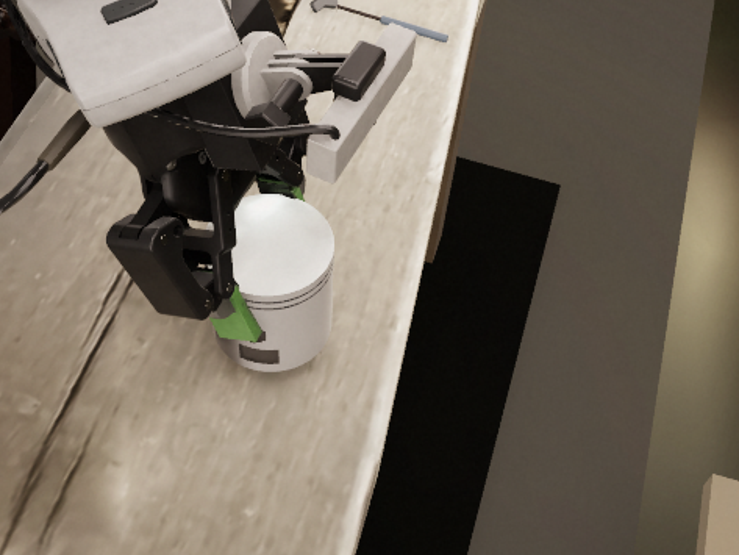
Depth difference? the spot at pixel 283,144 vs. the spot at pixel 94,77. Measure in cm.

approx. 18.7cm

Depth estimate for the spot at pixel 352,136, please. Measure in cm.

approx. 41.0cm

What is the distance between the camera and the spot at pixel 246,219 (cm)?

approx. 54.2cm

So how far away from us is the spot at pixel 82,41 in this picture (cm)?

approx. 38.2cm

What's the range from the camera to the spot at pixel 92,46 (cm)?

approx. 38.0cm

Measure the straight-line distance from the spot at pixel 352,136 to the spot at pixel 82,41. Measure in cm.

approx. 10.7cm

